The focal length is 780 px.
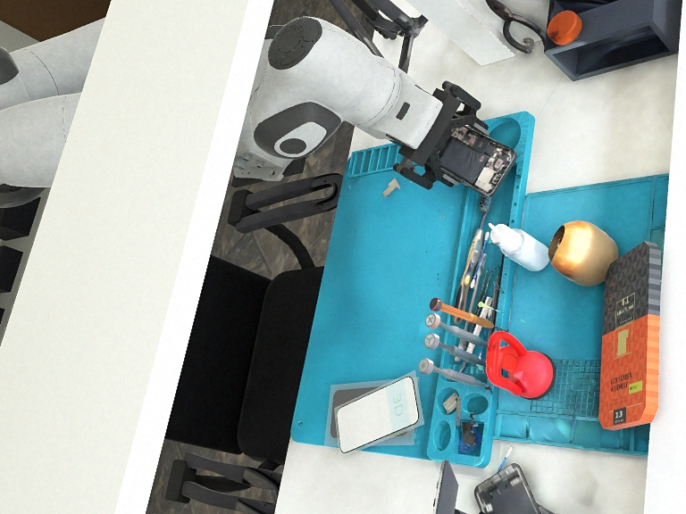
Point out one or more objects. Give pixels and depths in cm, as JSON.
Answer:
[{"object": "gold rounded container", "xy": [586, 262], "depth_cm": 88.3}, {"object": "white screen protector card", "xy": [360, 421], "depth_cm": 109.5}, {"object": "black tripod", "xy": [384, 29], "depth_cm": 132.1}, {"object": "orange black box", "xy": [618, 369], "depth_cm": 82.7}, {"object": "white squeeze bottle", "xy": [536, 261], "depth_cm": 96.5}, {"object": "orange disc", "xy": [562, 35], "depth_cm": 96.9}]

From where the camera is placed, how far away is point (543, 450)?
90.1cm

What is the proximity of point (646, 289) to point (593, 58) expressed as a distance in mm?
377

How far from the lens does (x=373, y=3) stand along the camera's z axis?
117.6 centimetres

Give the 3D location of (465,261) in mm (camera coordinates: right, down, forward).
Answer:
(169, 6, 1073)

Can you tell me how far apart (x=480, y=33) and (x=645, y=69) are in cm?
23.8

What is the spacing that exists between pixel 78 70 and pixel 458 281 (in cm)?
62.3

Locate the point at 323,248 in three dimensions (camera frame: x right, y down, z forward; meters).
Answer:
(-0.063, -0.028, 2.570)

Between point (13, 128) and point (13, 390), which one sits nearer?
point (13, 390)

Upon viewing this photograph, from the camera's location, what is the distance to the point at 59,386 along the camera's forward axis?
44.2 cm

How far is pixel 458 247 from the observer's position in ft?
3.53

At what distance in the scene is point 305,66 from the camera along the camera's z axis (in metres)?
0.85

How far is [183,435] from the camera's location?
173.7cm

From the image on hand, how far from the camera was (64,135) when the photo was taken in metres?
0.90

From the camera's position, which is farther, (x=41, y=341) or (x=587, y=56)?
(x=587, y=56)

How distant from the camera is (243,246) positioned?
289.9 centimetres

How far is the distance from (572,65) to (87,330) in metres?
0.80

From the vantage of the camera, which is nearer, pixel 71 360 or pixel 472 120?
pixel 71 360
